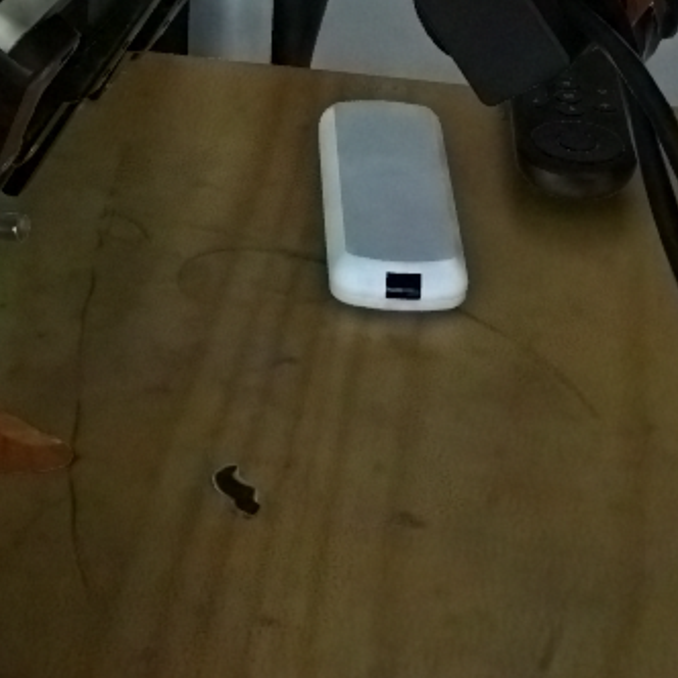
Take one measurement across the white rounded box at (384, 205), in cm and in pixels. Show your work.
Real span ≈ 3.9 cm
Endpoints: (324, 210), (453, 201)
Span in pixels = √((453 - 324)² + (210 - 201)²) = 129 px
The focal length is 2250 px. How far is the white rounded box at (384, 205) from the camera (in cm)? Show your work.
Distance = focal length × real span / span in pixels = 2250 × 3.9 / 129 = 68.0 cm
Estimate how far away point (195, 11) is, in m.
1.033
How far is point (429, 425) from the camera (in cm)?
59.8
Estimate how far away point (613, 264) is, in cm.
67.3
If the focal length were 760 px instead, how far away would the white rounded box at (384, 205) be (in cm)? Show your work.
Distance = focal length × real span / span in pixels = 760 × 3.9 / 129 = 23.0 cm
